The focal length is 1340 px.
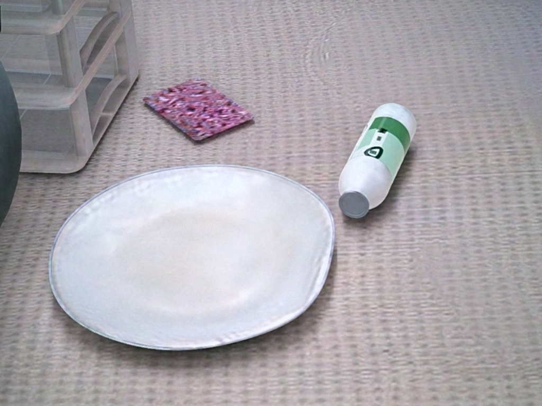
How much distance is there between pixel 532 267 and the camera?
35.90 inches

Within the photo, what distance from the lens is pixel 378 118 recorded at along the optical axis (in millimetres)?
1009

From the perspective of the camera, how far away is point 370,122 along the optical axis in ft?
3.32

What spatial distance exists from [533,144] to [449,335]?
24.0 cm

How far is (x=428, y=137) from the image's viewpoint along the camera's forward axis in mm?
1054

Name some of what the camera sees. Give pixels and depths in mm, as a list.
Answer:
- white plate (201,282): 910 mm
- purple patterned flat packet (213,110): 1096 mm

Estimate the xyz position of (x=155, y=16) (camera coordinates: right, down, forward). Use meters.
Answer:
(-0.107, -0.175, 1.249)

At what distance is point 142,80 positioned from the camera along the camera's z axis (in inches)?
45.33

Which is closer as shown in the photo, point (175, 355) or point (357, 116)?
point (175, 355)

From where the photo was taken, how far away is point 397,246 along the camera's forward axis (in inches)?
36.97

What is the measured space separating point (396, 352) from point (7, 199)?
444 millimetres

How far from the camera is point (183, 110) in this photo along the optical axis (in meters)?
1.10

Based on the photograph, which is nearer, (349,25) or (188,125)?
(188,125)

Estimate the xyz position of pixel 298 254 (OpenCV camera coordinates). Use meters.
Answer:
(0.019, 0.035, 0.924)

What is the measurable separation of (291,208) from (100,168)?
0.560 feet

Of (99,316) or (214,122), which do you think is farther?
(214,122)

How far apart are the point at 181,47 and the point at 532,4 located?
1.067ft

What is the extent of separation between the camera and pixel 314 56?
3.846 ft
